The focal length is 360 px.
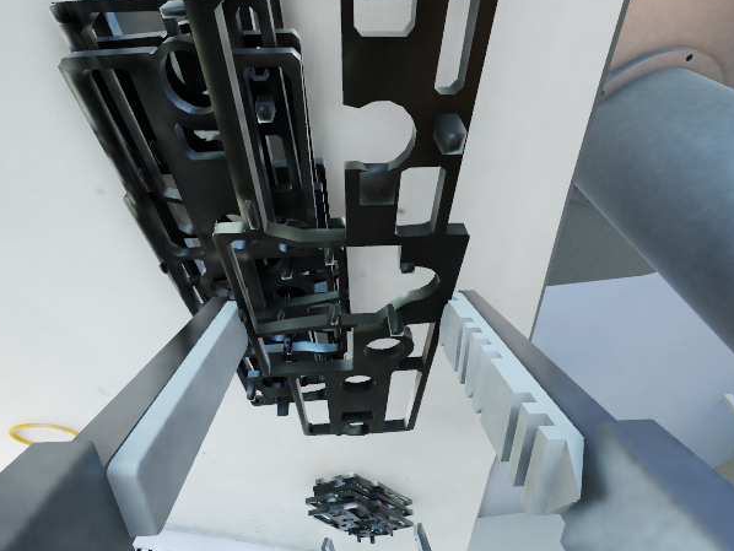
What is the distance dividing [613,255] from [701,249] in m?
0.366

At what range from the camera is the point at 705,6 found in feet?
1.328

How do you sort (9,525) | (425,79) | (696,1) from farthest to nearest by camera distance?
(696,1), (425,79), (9,525)

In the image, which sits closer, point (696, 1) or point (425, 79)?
point (425, 79)

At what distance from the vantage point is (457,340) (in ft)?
0.225

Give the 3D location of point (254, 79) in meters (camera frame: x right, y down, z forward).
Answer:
(-0.020, -0.035, 0.066)

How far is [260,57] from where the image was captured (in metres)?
0.059

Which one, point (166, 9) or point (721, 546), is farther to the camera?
point (166, 9)

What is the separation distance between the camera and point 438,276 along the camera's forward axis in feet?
0.230

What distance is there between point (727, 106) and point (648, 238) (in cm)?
13.2

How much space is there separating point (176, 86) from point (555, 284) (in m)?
0.737

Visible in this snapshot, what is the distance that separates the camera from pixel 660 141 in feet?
1.221

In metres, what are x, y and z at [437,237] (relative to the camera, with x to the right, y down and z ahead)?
(0.012, -0.006, 0.063)

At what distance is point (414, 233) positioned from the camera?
0.063m

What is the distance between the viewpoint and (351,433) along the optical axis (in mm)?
122

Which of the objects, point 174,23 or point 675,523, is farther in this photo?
point 174,23

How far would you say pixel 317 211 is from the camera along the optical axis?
0.086m

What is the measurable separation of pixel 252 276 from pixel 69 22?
0.183 ft

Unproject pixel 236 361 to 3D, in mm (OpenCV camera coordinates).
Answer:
(-26, 17, 69)

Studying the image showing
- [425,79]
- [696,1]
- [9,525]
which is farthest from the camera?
[696,1]

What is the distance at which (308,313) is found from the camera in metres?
0.112

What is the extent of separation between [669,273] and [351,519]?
0.372m

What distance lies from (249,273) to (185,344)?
3.6 centimetres
